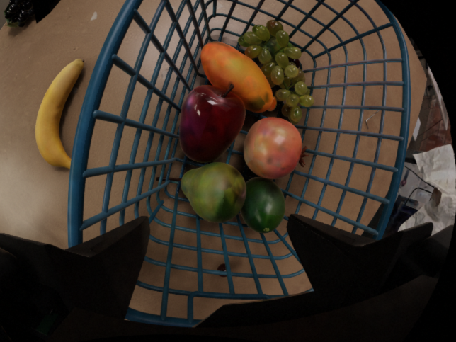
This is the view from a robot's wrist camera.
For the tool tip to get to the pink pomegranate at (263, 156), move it 5.5 cm right, 2.4 cm up and 10.5 cm forward.
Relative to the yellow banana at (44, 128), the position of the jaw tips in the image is lower.
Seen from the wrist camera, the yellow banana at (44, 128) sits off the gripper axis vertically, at 6.7 cm up.
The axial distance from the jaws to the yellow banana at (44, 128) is 11.0 cm.
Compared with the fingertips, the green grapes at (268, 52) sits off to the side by 7.2 cm right.
